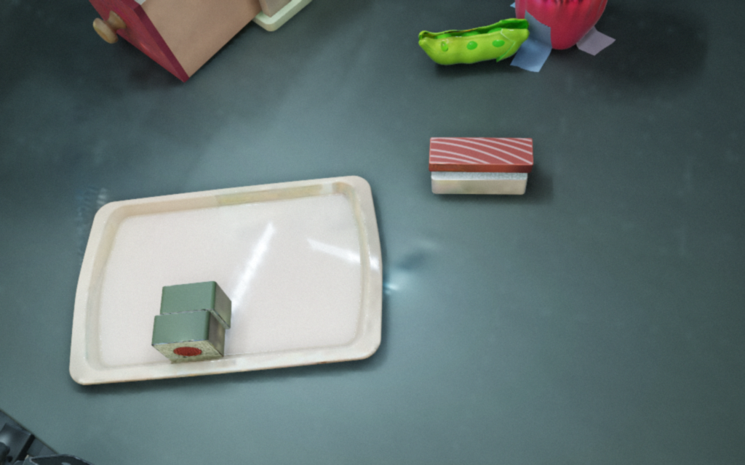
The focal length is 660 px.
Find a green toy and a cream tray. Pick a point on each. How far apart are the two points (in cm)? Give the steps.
Green toy: pixel (504, 42), depth ≈ 54.0 cm
Cream tray: pixel (274, 274), depth ≈ 48.6 cm
Difference across the image ≈ 25.8 cm
Depth difference = 54.0 − 48.6 = 5.4 cm
Total distance = √(difference across the image² + depth difference²) = √(25.8² + 5.4²) = 26.4 cm
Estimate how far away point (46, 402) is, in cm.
46.0
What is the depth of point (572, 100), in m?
0.535
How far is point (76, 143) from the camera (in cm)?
57.1
